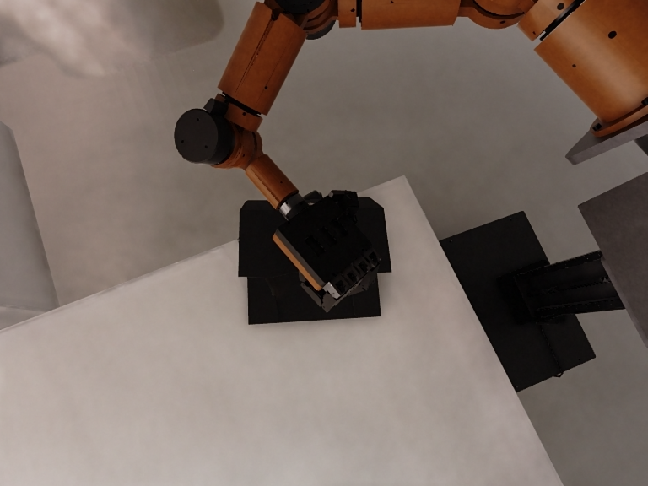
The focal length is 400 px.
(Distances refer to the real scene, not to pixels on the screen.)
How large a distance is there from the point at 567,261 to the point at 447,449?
0.575 meters

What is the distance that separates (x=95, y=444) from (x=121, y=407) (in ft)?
0.278

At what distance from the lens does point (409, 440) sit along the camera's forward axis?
886 mm

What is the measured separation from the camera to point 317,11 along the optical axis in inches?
22.96

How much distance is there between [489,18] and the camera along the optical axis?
0.610m

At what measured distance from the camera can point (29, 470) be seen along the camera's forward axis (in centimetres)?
81.6

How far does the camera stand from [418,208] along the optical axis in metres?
1.020

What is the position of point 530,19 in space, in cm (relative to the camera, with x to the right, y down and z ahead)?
(27.5, -29.8, 53.4)

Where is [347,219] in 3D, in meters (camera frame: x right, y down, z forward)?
(0.040, -0.040, 0.690)

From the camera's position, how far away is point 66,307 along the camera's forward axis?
0.897 meters

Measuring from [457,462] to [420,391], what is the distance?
0.168 m

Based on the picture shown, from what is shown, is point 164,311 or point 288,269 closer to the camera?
point 288,269

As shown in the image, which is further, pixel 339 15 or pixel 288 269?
pixel 288 269

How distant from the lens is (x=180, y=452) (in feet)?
2.771

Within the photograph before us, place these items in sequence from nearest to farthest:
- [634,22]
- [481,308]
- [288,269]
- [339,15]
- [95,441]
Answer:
[634,22] < [339,15] < [288,269] < [95,441] < [481,308]

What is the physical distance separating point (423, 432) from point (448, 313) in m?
0.274

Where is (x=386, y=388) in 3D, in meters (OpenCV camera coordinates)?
(0.143, 0.331, 0.909)

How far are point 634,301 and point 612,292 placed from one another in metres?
0.461

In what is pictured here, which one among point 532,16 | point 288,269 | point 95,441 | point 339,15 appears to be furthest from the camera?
point 95,441

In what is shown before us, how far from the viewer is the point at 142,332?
0.896m

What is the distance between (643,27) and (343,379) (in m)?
0.785

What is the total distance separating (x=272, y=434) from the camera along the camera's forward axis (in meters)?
0.867

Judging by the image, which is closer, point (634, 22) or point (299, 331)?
point (634, 22)
